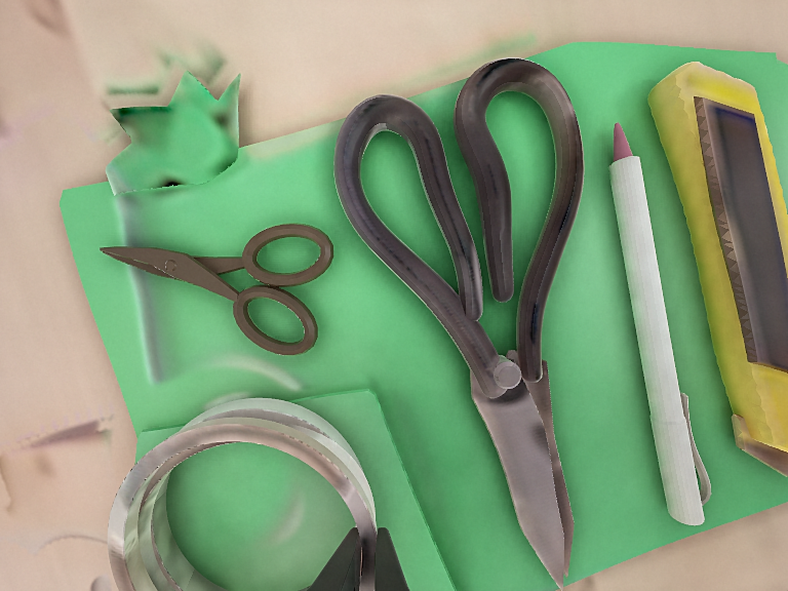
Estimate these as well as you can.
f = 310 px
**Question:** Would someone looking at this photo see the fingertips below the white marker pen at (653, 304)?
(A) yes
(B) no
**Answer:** (A) yes

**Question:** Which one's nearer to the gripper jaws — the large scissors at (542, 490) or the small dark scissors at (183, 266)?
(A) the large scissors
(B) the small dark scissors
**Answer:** (A) the large scissors

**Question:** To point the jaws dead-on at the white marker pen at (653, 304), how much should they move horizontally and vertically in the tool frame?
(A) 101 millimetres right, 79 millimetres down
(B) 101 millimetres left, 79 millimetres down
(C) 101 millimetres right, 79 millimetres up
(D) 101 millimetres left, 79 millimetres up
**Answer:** (C) 101 millimetres right, 79 millimetres up

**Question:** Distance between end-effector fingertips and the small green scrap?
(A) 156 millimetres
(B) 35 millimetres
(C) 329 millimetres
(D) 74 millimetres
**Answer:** (A) 156 millimetres

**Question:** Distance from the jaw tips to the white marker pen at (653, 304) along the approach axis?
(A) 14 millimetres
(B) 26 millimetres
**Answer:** (A) 14 millimetres

